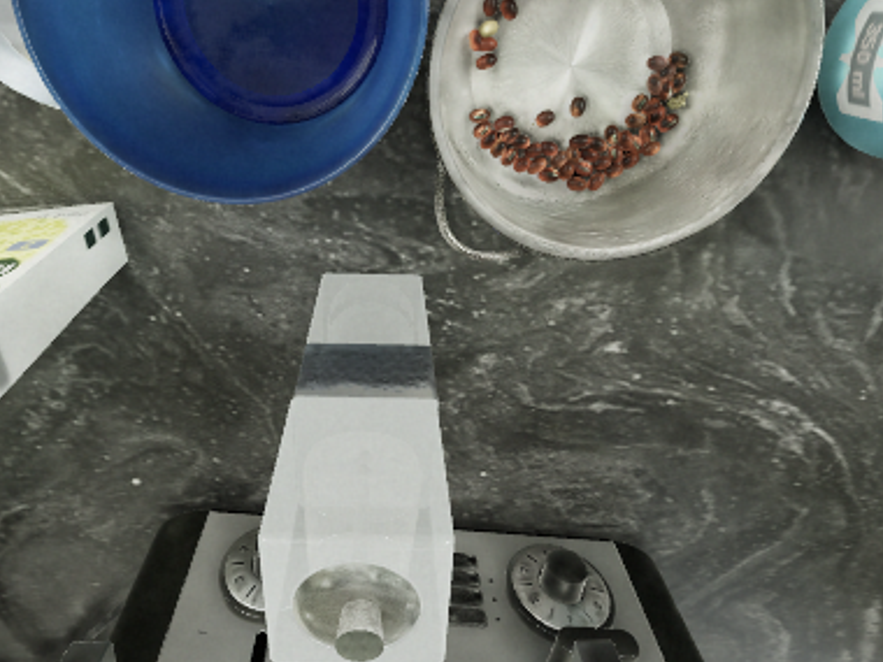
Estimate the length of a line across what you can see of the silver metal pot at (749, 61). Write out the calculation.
True size ≈ 12.1 cm
Opposite edges: (428, 56), (822, 56)
Size in pixels = 822 - 428 = 394 px
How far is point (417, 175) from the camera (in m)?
0.255
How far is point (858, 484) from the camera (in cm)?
32.5
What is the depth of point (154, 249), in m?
0.269
